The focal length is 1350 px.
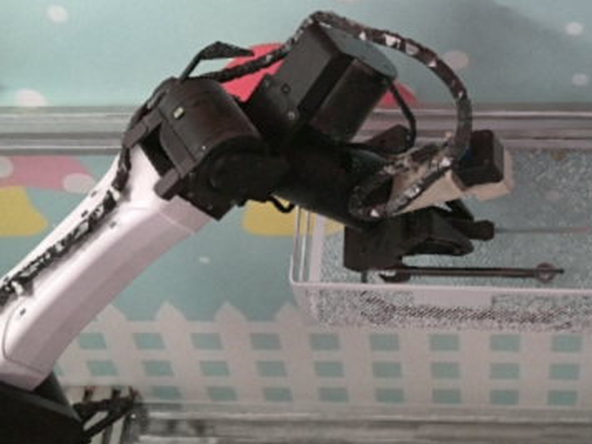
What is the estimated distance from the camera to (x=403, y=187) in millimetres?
982

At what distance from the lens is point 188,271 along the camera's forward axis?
1.296m

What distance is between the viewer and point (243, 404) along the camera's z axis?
146.0cm

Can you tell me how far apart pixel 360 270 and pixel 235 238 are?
258 mm

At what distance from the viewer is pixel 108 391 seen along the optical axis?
1459mm

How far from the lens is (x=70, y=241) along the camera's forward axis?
900 millimetres

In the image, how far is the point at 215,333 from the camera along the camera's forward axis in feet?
4.497

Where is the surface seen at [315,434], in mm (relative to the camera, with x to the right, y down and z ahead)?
(20, 224, 1427)

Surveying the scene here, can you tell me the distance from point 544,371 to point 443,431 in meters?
0.126

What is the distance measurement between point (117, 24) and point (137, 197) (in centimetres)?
21.9

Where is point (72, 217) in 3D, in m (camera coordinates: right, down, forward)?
(-0.151, -0.004, 0.924)

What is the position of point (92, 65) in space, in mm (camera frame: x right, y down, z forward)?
(-165, -127, 1101)

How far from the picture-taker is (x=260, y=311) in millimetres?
1335

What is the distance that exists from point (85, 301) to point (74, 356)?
0.512 meters

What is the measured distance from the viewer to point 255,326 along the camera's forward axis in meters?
1.355

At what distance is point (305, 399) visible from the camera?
1.454 meters
